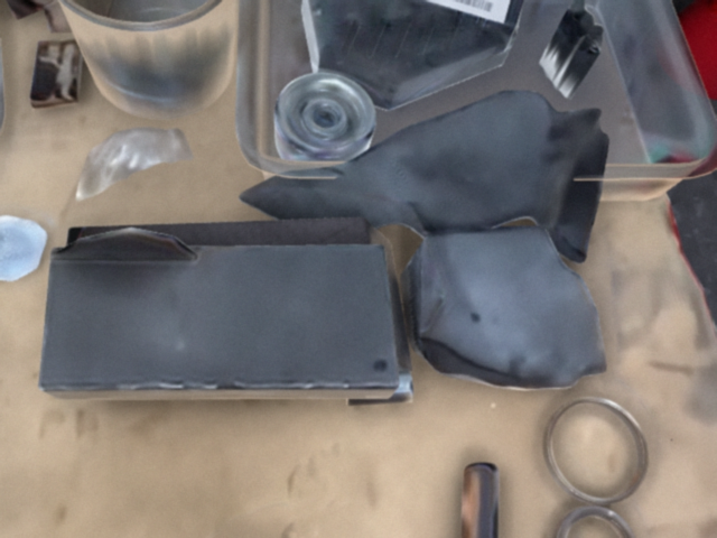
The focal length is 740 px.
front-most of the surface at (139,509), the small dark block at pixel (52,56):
the surface at (139,509)
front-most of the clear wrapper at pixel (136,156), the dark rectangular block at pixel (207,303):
the dark rectangular block
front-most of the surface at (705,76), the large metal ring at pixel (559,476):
the large metal ring at pixel (559,476)
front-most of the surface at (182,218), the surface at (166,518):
the surface at (166,518)
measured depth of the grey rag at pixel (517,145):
29 cm
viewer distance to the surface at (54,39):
36 cm
